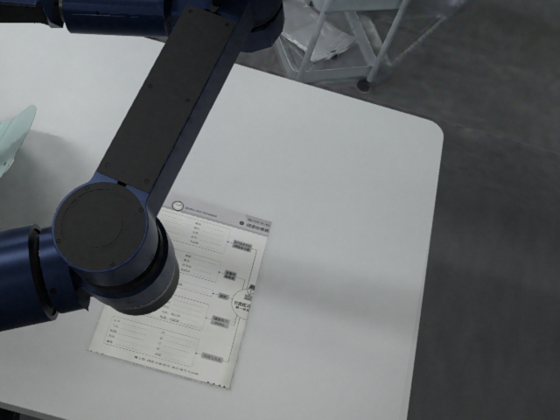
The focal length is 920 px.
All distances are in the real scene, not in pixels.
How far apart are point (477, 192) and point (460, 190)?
50mm

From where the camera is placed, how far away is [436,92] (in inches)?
110.71

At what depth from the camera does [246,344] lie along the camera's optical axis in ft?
4.473

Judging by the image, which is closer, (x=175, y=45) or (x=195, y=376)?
(x=175, y=45)

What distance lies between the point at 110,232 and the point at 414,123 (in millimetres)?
974

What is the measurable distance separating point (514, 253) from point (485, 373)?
387 mm

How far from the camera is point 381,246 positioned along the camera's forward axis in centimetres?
150.5

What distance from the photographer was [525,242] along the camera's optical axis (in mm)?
2565

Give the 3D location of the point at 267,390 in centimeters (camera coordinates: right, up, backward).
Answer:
(-1.8, -26.0, -133.0)

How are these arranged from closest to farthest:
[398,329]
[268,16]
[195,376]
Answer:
[268,16] < [195,376] < [398,329]

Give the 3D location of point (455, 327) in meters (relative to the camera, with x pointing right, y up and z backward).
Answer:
(0.450, -0.302, -2.372)

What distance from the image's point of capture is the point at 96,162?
1.487 m

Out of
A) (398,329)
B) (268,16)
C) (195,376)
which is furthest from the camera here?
(398,329)

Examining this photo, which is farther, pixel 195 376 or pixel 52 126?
pixel 52 126

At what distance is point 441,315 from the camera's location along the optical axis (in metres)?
2.384

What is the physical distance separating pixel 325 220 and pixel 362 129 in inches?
8.44

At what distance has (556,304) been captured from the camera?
2471 mm

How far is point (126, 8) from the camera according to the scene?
93.4cm

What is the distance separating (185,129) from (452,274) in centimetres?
174.6

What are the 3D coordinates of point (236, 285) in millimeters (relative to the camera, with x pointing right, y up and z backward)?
(-66, -116, -1412)

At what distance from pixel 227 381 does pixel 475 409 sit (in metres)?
1.111

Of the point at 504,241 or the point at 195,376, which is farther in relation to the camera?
the point at 504,241

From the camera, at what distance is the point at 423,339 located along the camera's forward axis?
7.657 ft
